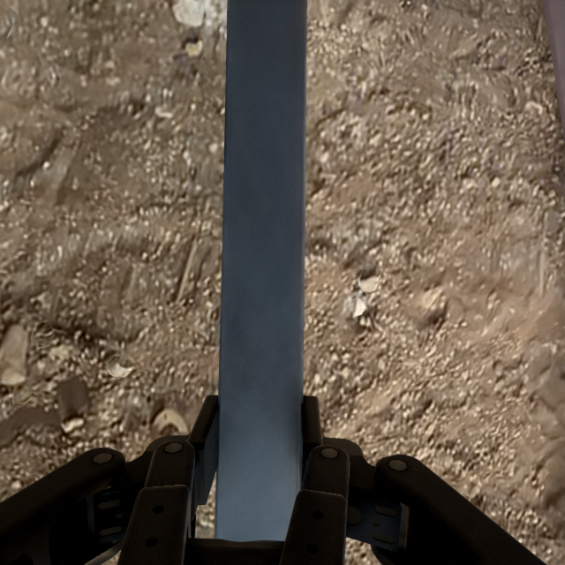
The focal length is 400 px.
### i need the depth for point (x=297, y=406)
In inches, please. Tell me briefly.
6 inches, roughly.

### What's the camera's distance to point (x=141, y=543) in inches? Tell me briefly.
I'd estimate 3 inches.

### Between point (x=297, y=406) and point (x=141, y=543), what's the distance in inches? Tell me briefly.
Looks like 3 inches.

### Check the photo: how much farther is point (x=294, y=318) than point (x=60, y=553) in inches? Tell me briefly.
About 2 inches.

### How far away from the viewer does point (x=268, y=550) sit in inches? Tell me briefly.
It's 3 inches away.

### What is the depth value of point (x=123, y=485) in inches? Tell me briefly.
4 inches, roughly.

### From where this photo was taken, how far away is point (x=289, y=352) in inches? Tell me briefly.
6 inches from the camera.

